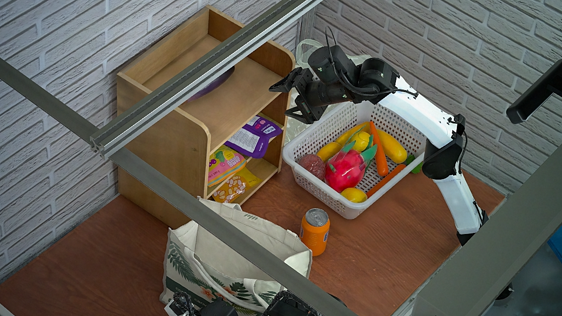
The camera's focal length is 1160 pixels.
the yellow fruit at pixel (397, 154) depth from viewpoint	3.0m
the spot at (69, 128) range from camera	1.7m
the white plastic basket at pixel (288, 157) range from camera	2.8m
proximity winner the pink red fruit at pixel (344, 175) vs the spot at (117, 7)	The spot at (117, 7)
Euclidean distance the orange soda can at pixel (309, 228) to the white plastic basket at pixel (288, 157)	0.2m
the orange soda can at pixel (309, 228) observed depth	2.7m
